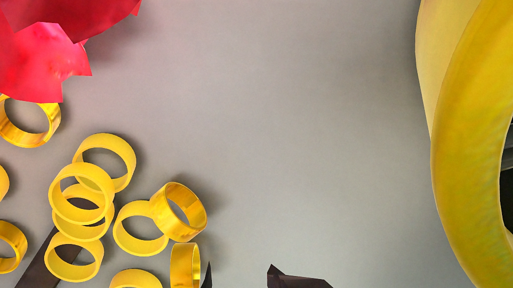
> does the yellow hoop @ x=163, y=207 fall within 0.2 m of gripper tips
Yes.
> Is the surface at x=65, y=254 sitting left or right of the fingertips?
Left.
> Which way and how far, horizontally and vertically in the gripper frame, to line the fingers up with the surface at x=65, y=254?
Left by 0.084 m / down by 0.100 m.
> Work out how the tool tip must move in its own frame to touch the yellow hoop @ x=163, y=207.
Left by 0.032 m / down by 0.058 m / forward by 0.097 m.
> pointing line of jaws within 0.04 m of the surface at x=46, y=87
No.
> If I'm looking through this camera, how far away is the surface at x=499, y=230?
~0.152 m.
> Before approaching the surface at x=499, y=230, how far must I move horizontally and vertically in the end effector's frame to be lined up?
Right by 0.068 m / down by 0.010 m.
